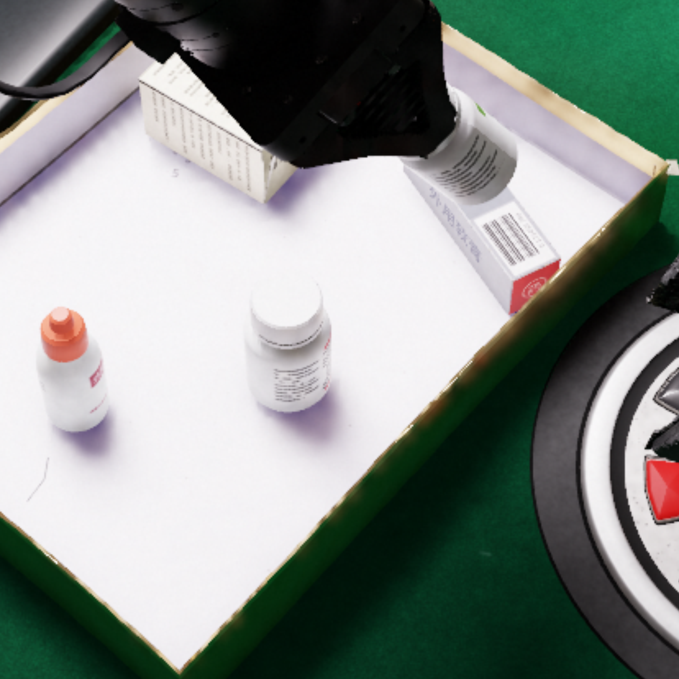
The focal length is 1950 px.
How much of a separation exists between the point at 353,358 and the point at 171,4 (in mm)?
298

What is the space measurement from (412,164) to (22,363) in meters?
0.227

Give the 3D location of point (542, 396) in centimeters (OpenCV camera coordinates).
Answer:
(8.5, 2.4, 83.0)

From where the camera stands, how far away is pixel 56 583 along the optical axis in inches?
29.85

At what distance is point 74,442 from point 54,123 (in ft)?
0.505

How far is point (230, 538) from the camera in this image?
2.594 ft

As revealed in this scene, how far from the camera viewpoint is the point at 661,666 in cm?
76.6

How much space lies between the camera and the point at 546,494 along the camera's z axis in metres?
0.805

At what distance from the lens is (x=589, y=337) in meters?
0.845

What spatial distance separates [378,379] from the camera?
0.830 metres

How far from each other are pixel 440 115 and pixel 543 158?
9.52 inches

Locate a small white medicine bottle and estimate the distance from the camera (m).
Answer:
(294, 379), 0.796 m

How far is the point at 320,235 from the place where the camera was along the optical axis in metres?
0.869

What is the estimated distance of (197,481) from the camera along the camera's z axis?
0.804m

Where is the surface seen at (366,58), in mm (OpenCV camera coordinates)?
(8, -84, 581)

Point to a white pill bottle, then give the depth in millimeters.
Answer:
(478,173), 695 millimeters
